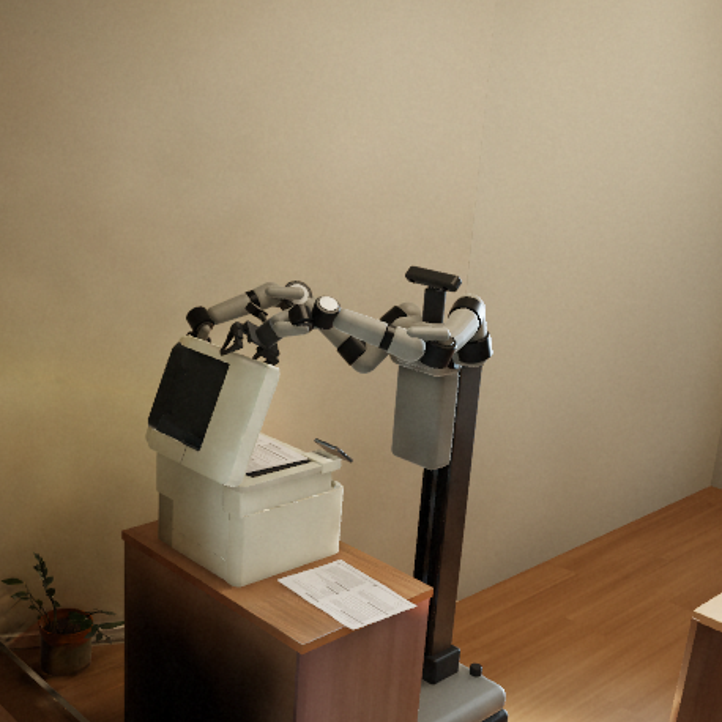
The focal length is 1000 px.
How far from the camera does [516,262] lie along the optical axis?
12.281ft

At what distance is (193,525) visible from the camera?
2.57m

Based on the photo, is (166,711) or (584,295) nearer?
(166,711)

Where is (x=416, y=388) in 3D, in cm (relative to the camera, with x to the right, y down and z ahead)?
(15.6, 7.8, 279.4)

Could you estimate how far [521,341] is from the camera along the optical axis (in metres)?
3.88

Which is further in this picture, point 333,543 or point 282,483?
point 333,543

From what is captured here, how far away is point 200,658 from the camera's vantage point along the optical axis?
2.55 metres

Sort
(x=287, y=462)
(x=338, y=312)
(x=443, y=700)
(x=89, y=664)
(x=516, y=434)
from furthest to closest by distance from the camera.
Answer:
(x=516, y=434)
(x=89, y=664)
(x=443, y=700)
(x=287, y=462)
(x=338, y=312)

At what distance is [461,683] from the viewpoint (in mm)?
3095

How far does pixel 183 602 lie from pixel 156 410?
19.95 inches

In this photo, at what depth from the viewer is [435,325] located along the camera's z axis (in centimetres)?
272.9

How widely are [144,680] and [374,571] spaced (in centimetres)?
74.9

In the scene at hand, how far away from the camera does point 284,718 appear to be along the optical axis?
2324 millimetres

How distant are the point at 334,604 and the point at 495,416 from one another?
1.63 m

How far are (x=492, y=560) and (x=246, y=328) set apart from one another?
209.9 cm

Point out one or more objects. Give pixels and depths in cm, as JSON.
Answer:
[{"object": "white printer", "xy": [194, 407], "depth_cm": 251.9}, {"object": "green plant", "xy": [59, 650], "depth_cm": 326.5}]

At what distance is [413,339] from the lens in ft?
7.79

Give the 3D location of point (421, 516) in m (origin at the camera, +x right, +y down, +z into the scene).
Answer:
(0.183, 0.469, 3.006)
